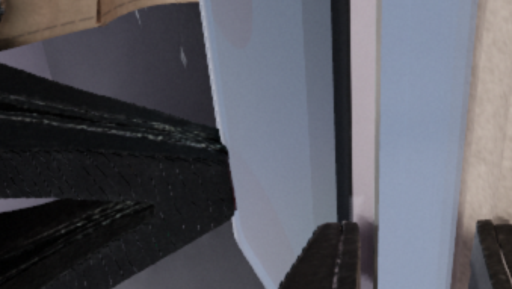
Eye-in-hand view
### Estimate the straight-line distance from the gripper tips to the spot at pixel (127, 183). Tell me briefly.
Looks like 6.2 cm.

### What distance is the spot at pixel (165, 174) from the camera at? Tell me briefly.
About 14.6 cm.

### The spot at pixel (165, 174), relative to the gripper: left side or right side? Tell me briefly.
left

